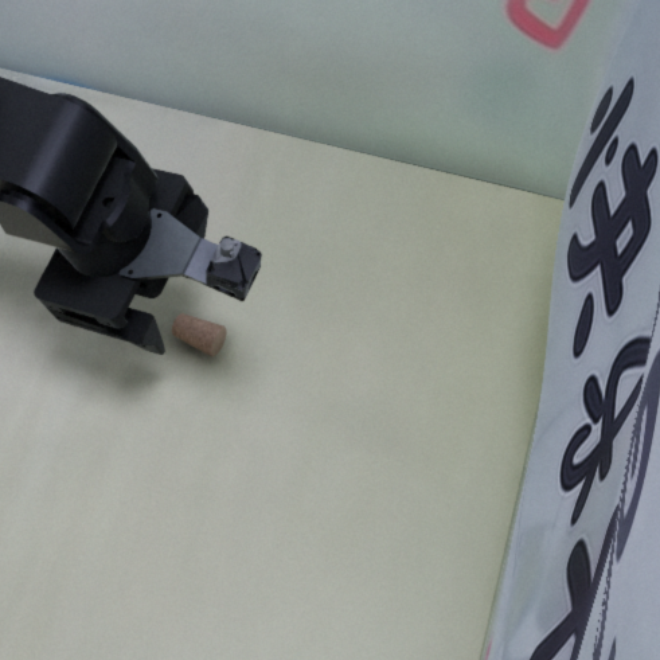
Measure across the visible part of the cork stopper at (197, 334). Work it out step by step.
Physical span ~ 3.8 cm
Opposite edges: (172, 326), (224, 343)
Span in pixels = sqrt((224 - 172)**2 + (343 - 326)**2) = 55 px
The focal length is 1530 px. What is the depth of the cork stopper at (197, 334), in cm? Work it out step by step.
Distance = focal length * physical span / span in pixels = 1530 * 3.8 / 55 = 105.7 cm
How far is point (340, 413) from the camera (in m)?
1.037
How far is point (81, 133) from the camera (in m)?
0.846
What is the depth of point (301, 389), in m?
1.047
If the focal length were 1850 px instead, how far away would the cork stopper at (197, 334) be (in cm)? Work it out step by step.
Distance = focal length * physical span / span in pixels = 1850 * 3.8 / 55 = 127.8 cm
